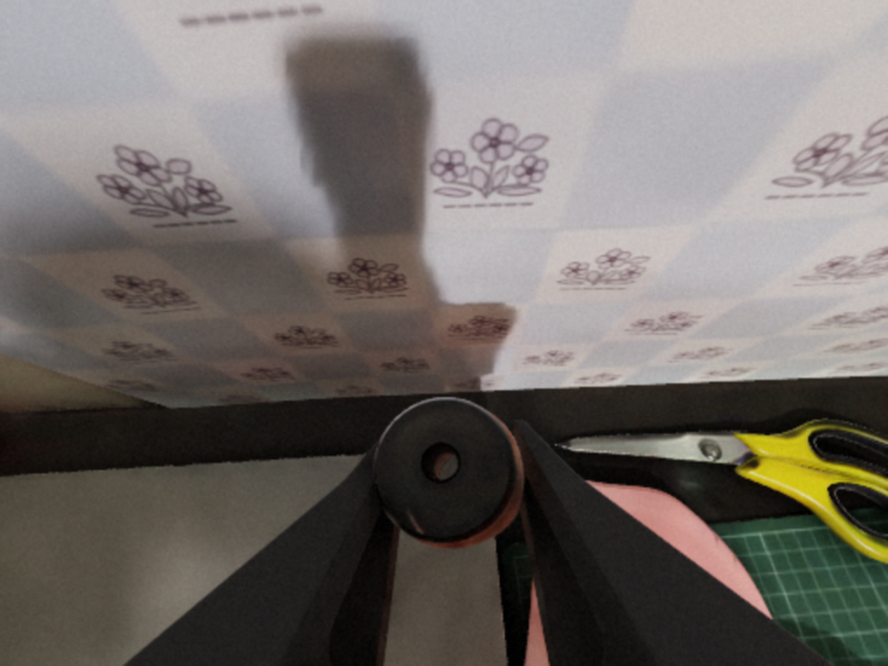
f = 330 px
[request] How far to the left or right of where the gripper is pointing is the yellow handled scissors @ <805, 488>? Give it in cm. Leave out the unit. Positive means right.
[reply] 21.5
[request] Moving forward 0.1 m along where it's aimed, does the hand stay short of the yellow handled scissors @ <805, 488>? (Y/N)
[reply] N
